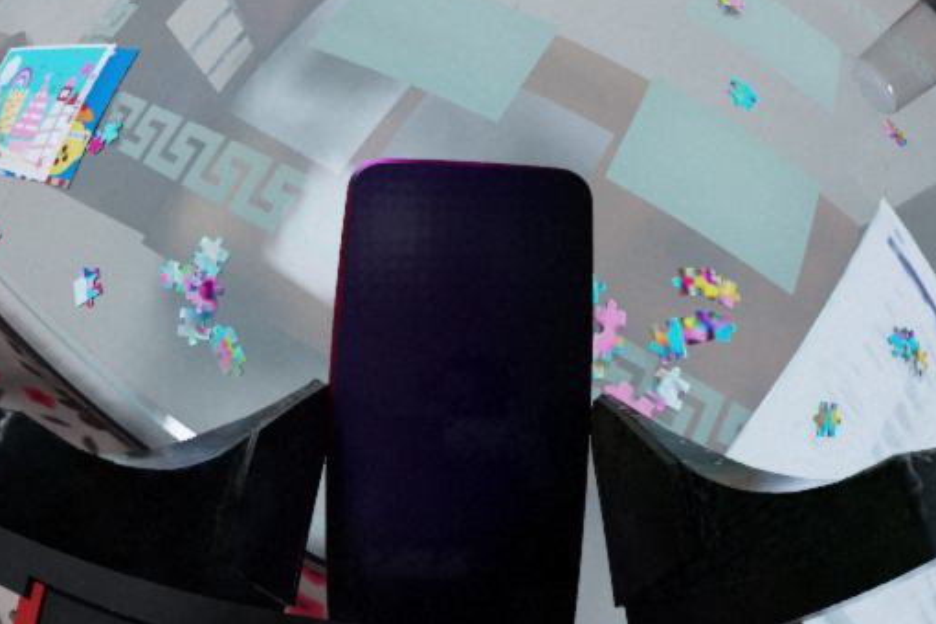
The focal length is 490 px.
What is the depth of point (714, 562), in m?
0.072
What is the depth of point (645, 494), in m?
0.101
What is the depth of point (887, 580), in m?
0.034
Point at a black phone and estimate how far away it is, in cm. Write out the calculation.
Location: (430, 267)
Endpoints: (328, 410), (590, 420)
Apparent span = sqrt((590 - 328)**2 + (420 - 410)**2) = 262 px
True span ~ 8.0 cm
Distance from the camera = focal length * true span / apparent span = 490 * 8.0 / 262 = 15.0 cm
